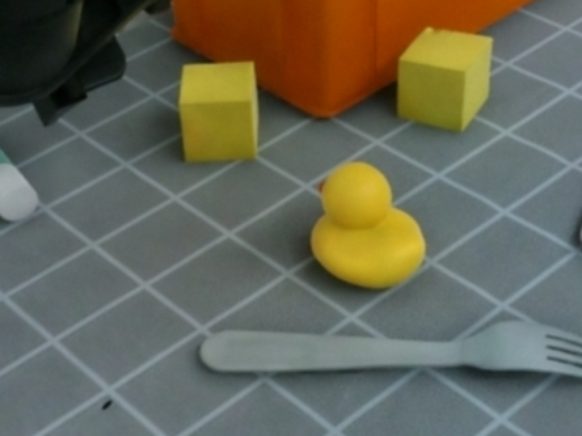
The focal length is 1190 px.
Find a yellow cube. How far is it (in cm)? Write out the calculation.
Pixel: (429, 87)
Endpoints: (435, 126), (450, 31)
Size in the image = √((450 − 435)² + (126 − 31)²) = 96 px
Physical size ≈ 4.7 cm
Depth = focal length × physical size / size in the image = 1190 × 4.7 / 96 = 58.3 cm
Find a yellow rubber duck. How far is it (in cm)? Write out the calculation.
Pixel: (355, 220)
Endpoints: (324, 180), (396, 283)
Size in the image = √((396 − 324)² + (283 − 180)²) = 126 px
Physical size ≈ 5.2 cm
Depth = focal length × physical size / size in the image = 1190 × 5.2 / 126 = 49.1 cm
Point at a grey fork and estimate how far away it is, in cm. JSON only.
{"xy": [486, 354], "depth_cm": 44.7}
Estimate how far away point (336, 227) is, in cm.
49.0
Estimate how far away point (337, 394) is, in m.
0.452
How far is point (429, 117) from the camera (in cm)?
57.7
